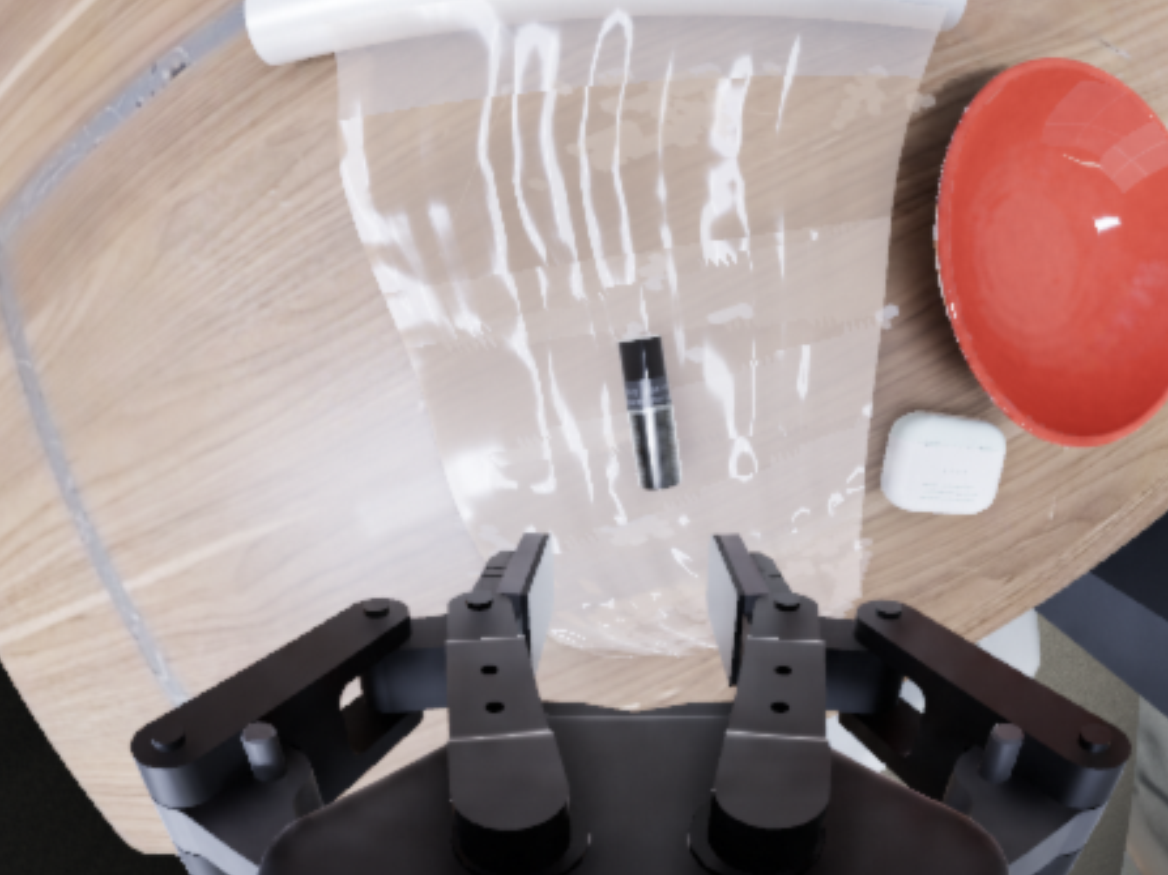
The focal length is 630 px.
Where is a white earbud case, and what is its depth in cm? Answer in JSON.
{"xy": [939, 461], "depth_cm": 24.7}
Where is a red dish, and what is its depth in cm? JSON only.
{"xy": [1111, 286], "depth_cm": 24.3}
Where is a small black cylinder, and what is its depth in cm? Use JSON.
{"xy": [659, 419], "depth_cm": 24.7}
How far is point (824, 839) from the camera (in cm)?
5.1
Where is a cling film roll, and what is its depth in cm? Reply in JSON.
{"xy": [278, 24], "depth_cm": 21.4}
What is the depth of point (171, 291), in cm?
26.7
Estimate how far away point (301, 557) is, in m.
0.28
